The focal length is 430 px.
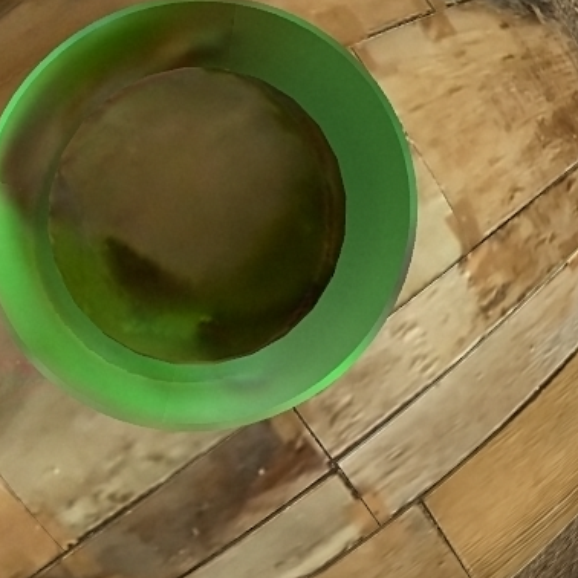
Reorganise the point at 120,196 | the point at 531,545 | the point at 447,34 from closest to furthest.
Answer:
1. the point at 120,196
2. the point at 447,34
3. the point at 531,545

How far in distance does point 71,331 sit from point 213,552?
12.7 centimetres

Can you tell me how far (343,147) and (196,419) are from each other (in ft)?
0.211

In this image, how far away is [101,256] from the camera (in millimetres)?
75

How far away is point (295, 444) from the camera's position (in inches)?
6.29

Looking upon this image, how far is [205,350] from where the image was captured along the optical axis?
0.269 feet

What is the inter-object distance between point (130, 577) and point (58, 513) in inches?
1.68

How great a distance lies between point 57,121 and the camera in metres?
0.076

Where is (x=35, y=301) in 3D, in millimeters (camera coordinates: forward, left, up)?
(74, 49, -1)

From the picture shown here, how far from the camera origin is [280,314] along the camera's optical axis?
0.084 meters

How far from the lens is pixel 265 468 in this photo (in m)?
0.158

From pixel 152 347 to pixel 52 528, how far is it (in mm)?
130

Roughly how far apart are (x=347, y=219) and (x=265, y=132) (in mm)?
30

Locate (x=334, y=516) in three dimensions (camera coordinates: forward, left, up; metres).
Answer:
(0.163, -0.019, -0.095)

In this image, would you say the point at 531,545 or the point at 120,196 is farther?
the point at 531,545

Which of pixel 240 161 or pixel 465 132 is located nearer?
pixel 240 161

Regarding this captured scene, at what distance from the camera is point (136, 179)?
0.246 ft

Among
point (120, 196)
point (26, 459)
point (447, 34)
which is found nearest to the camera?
point (120, 196)

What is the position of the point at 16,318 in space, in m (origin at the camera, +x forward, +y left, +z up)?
(0.065, 0.048, -0.004)

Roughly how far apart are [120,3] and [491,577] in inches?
12.63

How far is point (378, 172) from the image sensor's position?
83 mm

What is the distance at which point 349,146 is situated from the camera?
0.090 m

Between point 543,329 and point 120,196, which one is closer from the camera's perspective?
point 120,196
